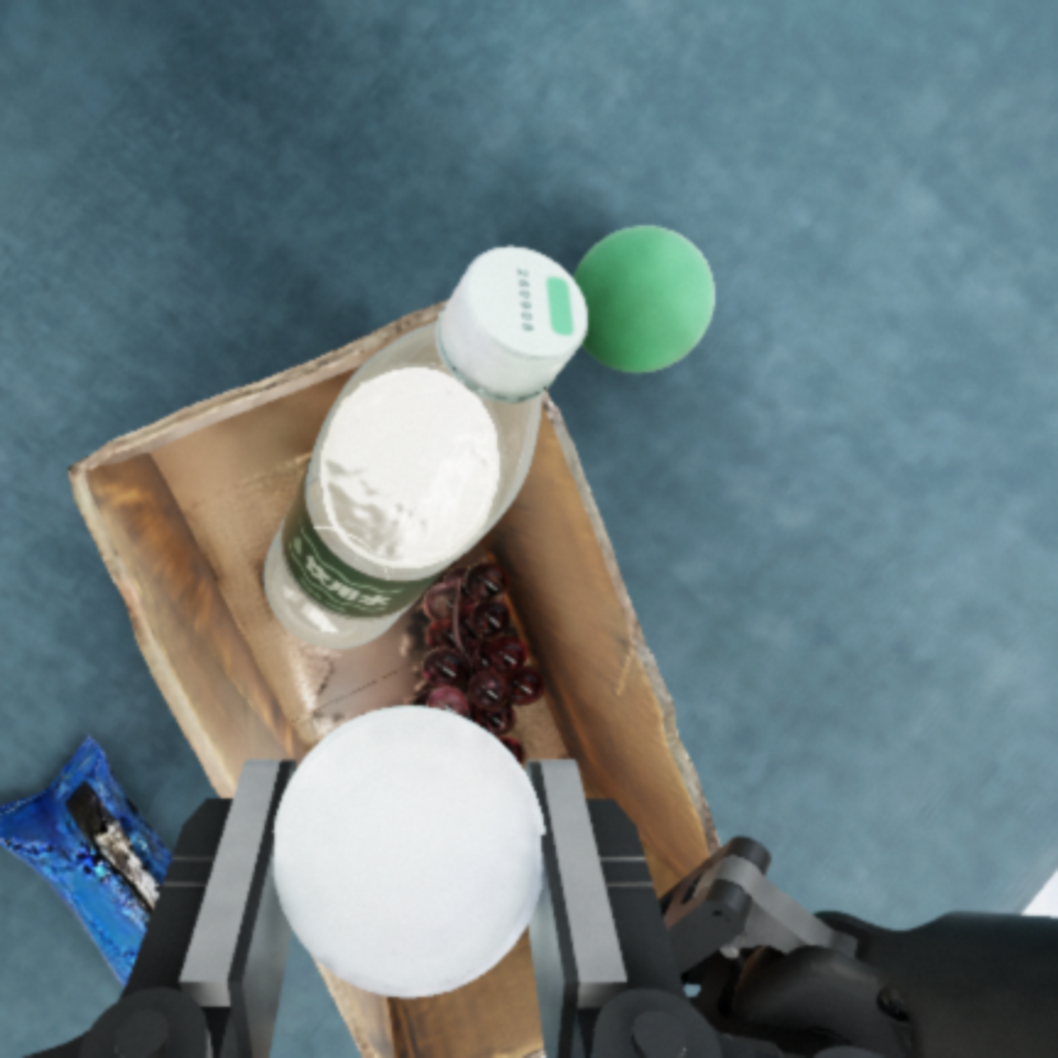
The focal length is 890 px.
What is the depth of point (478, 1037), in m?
0.306
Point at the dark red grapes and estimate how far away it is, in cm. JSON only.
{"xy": [478, 620], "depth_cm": 40.3}
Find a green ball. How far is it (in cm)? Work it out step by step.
Pixel: (657, 326)
Edge pixels: (637, 225), (653, 369)
Apparent size = sqrt((653 - 637)^2 + (369 - 225)^2) = 145 px
True size ≈ 6.2 cm
Distance from the camera = focal length * true size / apparent size = 890 * 6.2 / 145 = 38.1 cm
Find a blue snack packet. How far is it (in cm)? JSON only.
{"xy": [62, 843], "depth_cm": 38.9}
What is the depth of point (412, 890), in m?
0.111
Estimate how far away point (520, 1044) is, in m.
0.298
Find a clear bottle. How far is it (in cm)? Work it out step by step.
Pixel: (339, 579)
Edge pixels: (315, 444), (468, 550)
Apparent size = sqrt((468 - 315)^2 + (550 - 444)^2) = 186 px
True size ≈ 5.9 cm
Distance from the camera = focal length * true size / apparent size = 890 * 5.9 / 186 = 28.2 cm
